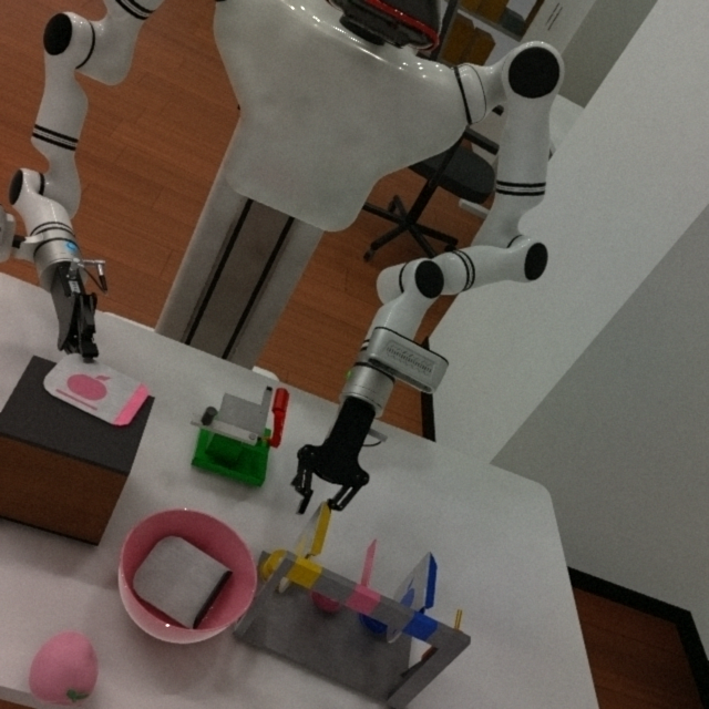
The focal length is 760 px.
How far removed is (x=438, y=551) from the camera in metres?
1.095

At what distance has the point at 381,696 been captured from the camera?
0.869 metres

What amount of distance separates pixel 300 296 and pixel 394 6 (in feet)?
6.474

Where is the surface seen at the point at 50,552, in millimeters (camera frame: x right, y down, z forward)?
(-332, 216, 826)

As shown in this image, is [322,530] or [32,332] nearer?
[322,530]

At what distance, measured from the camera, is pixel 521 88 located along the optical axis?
3.305 feet

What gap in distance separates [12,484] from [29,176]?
45.5 centimetres

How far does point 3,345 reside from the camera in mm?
1012

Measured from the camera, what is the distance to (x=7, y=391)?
3.144ft

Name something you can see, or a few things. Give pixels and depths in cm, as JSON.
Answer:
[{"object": "brown box", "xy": [60, 496], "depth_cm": 80.3}, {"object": "rack", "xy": [330, 639], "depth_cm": 89.4}]

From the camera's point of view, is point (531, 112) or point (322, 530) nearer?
point (322, 530)

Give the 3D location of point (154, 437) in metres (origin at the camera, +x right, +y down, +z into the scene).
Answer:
(-0.268, 0.110, 1.013)

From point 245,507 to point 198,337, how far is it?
1.780ft

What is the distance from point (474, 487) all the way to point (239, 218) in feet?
1.979

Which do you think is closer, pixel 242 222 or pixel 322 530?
pixel 322 530

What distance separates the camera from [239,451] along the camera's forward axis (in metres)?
1.002

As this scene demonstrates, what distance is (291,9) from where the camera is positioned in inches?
37.48

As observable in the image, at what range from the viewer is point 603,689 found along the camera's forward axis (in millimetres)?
2065
